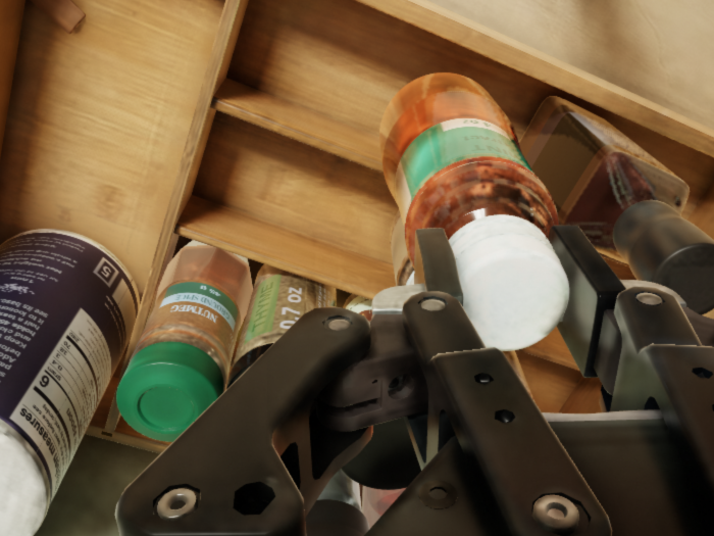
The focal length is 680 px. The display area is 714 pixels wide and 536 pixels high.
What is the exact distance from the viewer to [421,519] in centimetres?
8.7

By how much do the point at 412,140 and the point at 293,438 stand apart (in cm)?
13.8

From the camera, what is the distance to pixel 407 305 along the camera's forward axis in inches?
5.13

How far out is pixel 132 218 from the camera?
359 millimetres

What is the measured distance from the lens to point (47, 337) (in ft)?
0.950

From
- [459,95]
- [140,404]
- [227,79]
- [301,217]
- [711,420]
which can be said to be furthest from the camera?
[301,217]

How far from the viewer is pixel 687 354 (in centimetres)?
10.6

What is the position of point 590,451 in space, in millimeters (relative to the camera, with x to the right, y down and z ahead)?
(34, 27, 98)

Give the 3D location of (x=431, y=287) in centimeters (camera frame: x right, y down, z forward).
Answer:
(1.6, 0.4, 14.3)

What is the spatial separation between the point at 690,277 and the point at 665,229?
0.018 meters

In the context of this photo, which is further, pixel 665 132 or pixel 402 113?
pixel 665 132

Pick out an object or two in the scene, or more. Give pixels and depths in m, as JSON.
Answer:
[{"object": "dark canister", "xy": [30, 342], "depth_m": 0.281}]

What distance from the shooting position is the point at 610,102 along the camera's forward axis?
29.2cm

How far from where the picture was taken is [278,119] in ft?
0.985

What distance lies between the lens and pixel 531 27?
0.327 metres

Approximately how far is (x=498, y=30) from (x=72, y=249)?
0.238 metres

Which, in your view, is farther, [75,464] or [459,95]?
[75,464]

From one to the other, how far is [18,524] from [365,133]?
228 mm
